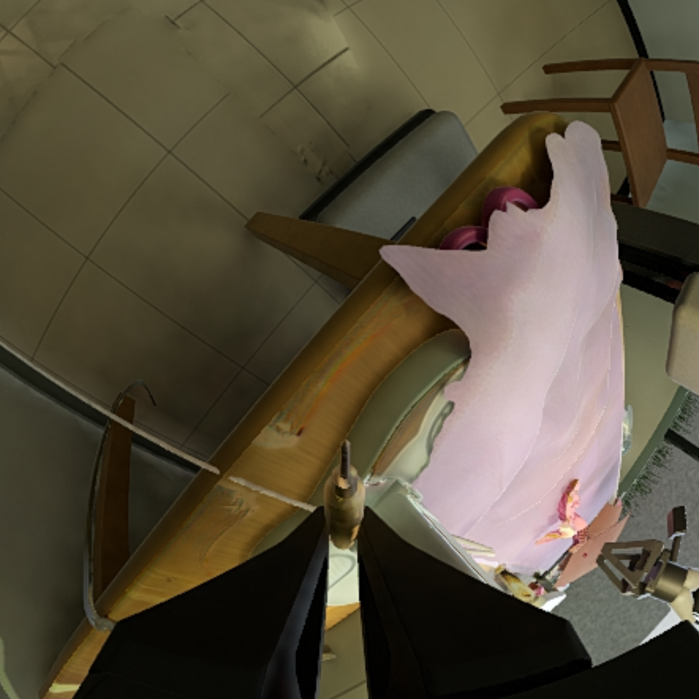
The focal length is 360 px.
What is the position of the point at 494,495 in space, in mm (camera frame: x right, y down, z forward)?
(93, 93, 202)

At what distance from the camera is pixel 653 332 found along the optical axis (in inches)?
41.07

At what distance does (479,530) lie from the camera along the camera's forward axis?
28.2 cm

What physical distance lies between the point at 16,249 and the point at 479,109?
4.442 feet

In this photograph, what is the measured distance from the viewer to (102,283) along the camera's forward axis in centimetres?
68.2

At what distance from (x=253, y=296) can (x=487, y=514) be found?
29.75 inches

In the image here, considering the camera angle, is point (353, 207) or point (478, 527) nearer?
point (478, 527)

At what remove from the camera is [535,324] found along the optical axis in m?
0.153

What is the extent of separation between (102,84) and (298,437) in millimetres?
879

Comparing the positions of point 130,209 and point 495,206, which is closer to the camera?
point 495,206

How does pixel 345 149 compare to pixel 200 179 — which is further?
pixel 345 149

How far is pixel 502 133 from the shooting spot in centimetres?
14.8

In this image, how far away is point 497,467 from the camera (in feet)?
0.608

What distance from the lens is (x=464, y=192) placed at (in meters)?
0.142

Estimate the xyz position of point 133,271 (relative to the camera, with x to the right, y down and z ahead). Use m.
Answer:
(-0.498, -0.184, 0.710)

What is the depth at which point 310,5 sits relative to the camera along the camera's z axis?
23.59 inches

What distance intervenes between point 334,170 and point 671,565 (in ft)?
3.421
